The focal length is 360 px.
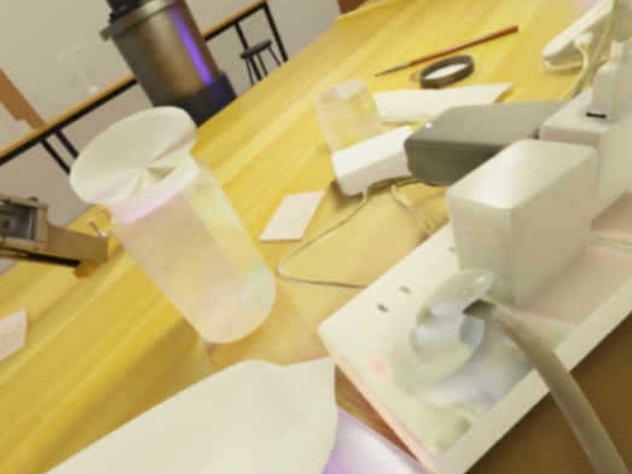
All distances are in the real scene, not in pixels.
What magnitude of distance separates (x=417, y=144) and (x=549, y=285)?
9.0 cm

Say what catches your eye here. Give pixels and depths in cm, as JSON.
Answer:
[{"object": "grey plug", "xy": [452, 333], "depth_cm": 11.8}, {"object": "white charger block", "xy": [527, 240], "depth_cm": 11.7}, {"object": "white paper rectangle", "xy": [3, 334], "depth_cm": 30.6}]

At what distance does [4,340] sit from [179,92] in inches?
21.00

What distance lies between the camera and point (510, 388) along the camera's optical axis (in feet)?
0.375

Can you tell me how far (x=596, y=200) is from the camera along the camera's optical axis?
14.2 cm

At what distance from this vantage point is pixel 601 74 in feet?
0.404

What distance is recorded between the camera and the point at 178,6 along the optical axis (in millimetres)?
643

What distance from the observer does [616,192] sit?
14.8 centimetres

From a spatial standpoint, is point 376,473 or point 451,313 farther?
point 451,313

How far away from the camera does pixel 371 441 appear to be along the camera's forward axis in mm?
83

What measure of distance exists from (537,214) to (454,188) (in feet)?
0.081

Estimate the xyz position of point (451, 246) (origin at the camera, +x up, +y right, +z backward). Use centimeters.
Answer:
(-0.4, 5.9, -16.8)

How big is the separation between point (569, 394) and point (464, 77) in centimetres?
35.1

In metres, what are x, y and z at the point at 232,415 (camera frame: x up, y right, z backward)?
(-0.037, -0.018, -0.074)

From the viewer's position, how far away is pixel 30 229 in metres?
0.222

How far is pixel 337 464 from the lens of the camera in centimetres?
8.0

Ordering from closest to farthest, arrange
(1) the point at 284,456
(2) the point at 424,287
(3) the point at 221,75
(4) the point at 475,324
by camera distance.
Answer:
(1) the point at 284,456 < (4) the point at 475,324 < (2) the point at 424,287 < (3) the point at 221,75

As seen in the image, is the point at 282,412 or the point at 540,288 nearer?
the point at 282,412
